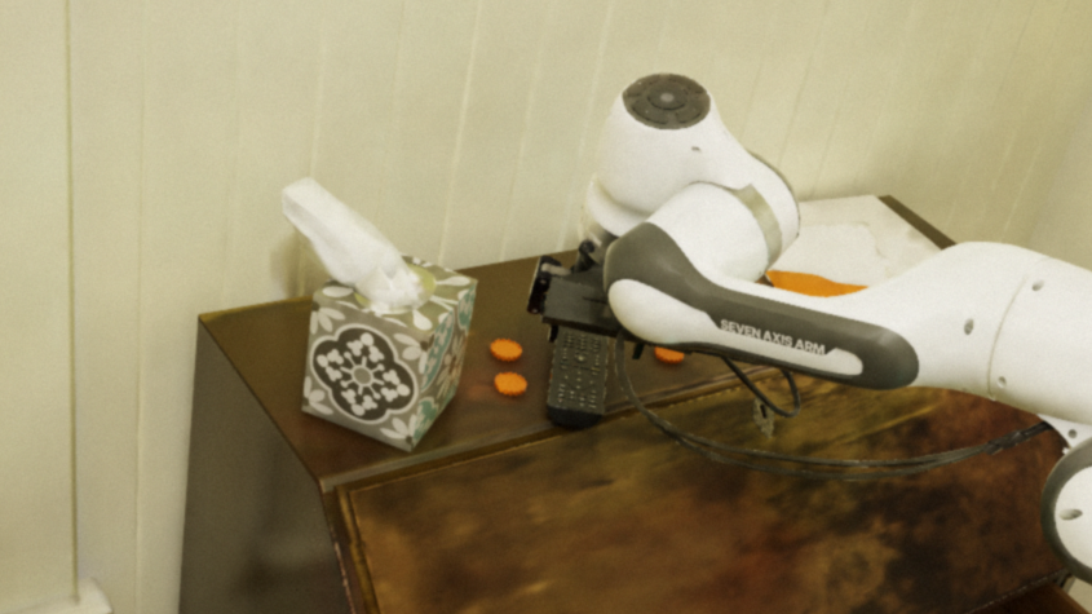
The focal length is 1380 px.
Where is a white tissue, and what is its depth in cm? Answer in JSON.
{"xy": [353, 255], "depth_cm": 120.6}
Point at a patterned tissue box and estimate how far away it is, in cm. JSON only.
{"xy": [396, 380], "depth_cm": 122.3}
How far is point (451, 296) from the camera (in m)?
1.246
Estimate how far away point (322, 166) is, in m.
1.370
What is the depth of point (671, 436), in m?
1.067
